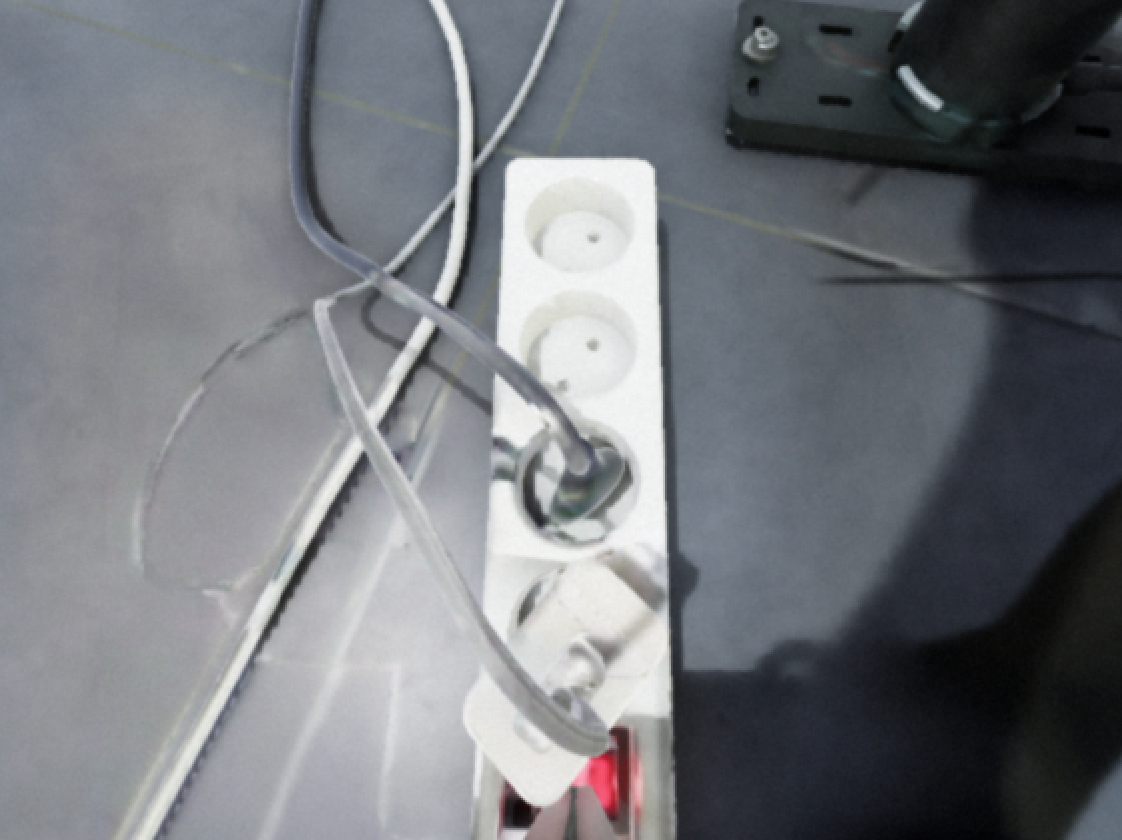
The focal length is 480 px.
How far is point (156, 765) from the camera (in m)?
0.16
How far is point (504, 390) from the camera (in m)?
0.16
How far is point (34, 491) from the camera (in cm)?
18.4
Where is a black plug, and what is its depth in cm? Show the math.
Location: (563, 511)
Edge pixels: (562, 524), (607, 447)
Size in pixels = sqrt((607 - 562)^2 + (524 - 447)^2) = 89 px
Actual size ≈ 2.8 cm
Depth = focal length * actual size / size in pixels = 480 * 2.8 / 89 = 15.1 cm
